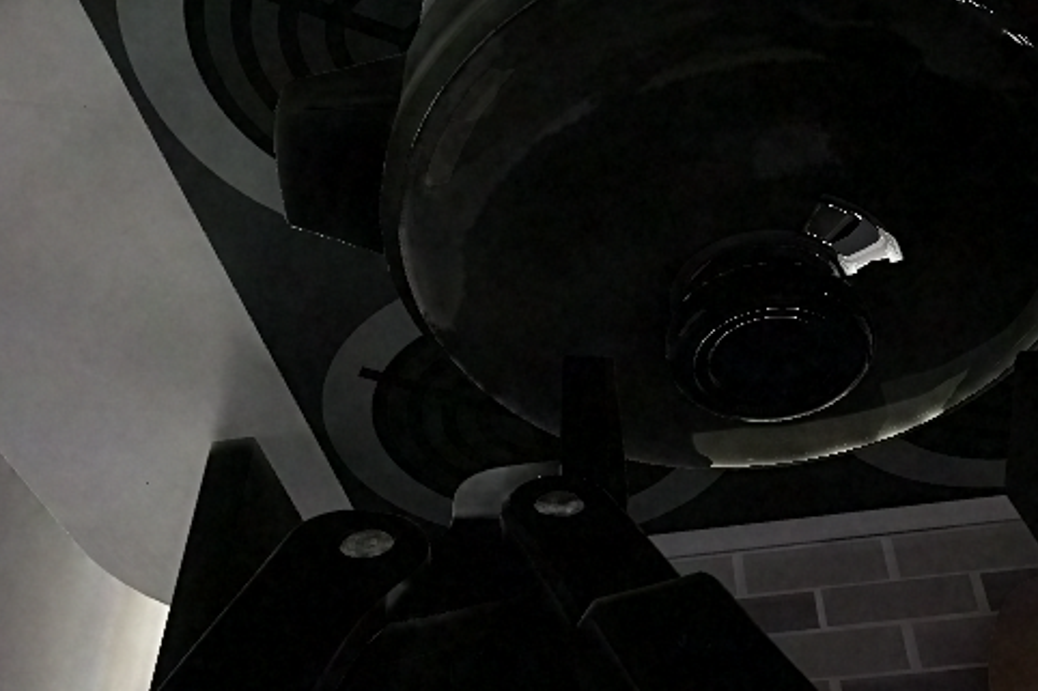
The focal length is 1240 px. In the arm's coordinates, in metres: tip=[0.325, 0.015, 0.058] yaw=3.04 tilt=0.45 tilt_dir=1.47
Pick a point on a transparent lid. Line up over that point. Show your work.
Transparent lid: at (812, 156)
Going straight down, the gripper lands at: (785, 315)
Offset right in the image ≈ 0.004 m
Offset up in the image ≈ 0.019 m
Image right, in the arm's axes = (cos(yaw), sin(yaw)) = (cos(3.04), sin(3.04)) = (-0.995, 0.101)
Image up, in the arm's axes = (-sin(yaw), cos(yaw)) = (-0.101, -0.995)
Move = offset right · image right + offset up · image up = 0.004 · (-0.995, 0.101) + 0.019 · (-0.101, -0.995) = (-0.006, -0.019) m
Goal = tip + move = (0.325, 0.015) + (-0.006, -0.019) = (0.319, -0.004) m
Length of the move = √((-0.006)² + (-0.019)²) = 0.01992 m
Already lined up (within 0.02 m)? 0.01992 < 0.02, so yes
